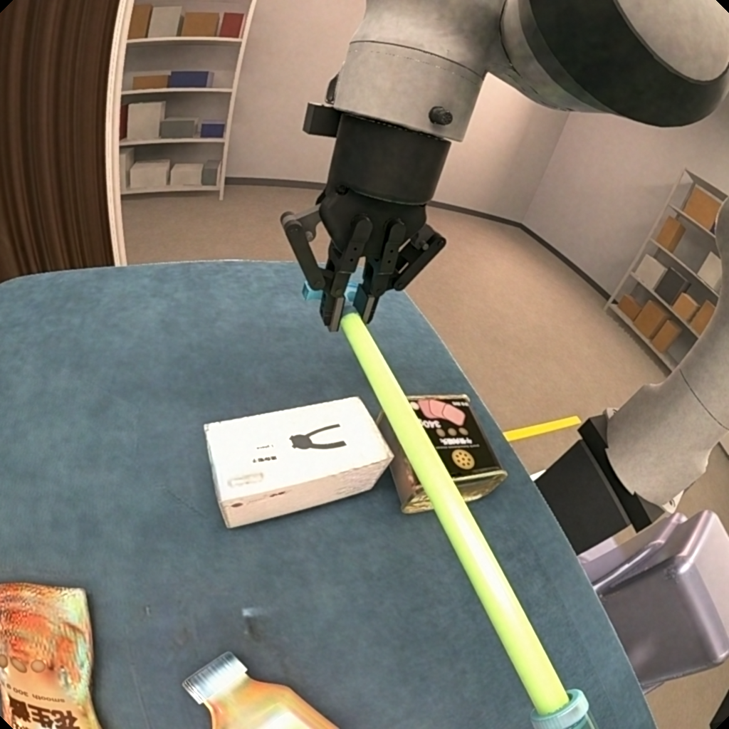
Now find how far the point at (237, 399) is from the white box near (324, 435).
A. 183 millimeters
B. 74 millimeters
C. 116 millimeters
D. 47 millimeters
C.
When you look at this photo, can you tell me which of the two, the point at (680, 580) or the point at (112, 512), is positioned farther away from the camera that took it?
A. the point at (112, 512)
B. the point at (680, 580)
B.
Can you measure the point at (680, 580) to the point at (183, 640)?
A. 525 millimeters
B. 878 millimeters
A.
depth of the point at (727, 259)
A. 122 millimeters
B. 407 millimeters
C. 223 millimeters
C.
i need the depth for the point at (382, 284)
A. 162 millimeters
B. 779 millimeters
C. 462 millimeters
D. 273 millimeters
D.
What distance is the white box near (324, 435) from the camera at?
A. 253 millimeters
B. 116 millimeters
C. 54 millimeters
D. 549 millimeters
A.
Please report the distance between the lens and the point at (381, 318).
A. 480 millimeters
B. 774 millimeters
A.
